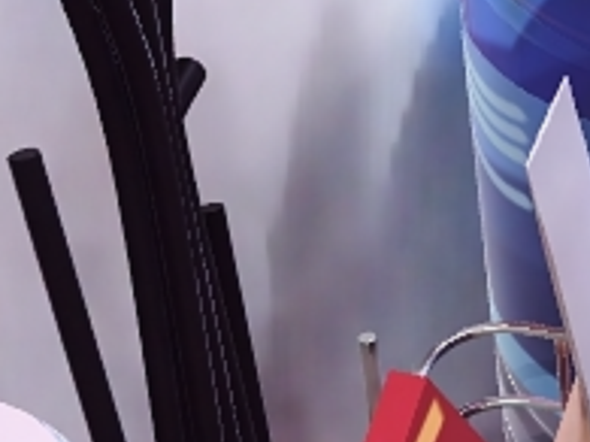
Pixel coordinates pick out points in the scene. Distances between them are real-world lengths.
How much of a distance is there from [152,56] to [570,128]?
0.286 feet

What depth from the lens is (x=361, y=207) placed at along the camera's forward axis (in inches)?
28.77

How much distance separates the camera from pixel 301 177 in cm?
69.9

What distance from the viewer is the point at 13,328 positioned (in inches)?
23.62

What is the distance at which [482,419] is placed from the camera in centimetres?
82.4

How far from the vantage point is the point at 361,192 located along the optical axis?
2.392 ft

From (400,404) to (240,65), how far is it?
0.178m

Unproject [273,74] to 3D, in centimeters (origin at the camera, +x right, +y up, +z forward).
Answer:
(-0.5, 3.4, 67.7)

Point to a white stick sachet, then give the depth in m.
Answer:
[579, 228], 0.593 m

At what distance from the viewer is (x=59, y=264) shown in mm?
542

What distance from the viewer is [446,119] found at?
0.765 m

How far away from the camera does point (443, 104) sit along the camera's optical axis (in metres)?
0.761

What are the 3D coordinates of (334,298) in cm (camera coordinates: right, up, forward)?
(1.0, -1.9, 72.7)

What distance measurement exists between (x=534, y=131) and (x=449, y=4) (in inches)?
2.95
